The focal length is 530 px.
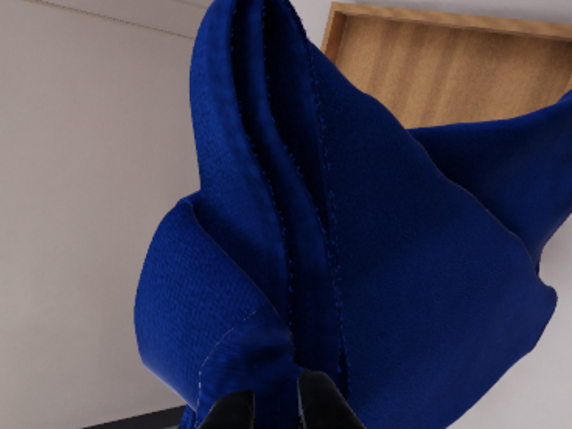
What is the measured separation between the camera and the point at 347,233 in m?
0.169

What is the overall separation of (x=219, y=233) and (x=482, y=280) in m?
0.144

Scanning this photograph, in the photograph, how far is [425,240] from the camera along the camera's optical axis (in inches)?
7.74

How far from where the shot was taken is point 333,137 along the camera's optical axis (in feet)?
0.494

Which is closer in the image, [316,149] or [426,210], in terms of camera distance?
[316,149]

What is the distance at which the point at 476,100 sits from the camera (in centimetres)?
41.6

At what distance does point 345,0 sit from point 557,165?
0.355 meters

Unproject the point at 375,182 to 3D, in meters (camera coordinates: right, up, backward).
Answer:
(0.028, 0.010, -0.169)

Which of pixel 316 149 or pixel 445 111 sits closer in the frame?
pixel 316 149

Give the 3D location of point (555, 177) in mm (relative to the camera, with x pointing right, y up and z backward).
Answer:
(129, 17, -258)

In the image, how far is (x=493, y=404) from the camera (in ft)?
1.342

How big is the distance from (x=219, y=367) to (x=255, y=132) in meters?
0.054

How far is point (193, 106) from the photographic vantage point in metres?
0.129

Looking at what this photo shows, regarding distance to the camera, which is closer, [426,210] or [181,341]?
[181,341]

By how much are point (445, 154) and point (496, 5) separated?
0.273m

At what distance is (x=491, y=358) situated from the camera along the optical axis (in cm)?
28.1

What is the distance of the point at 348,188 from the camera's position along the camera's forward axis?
16.2cm
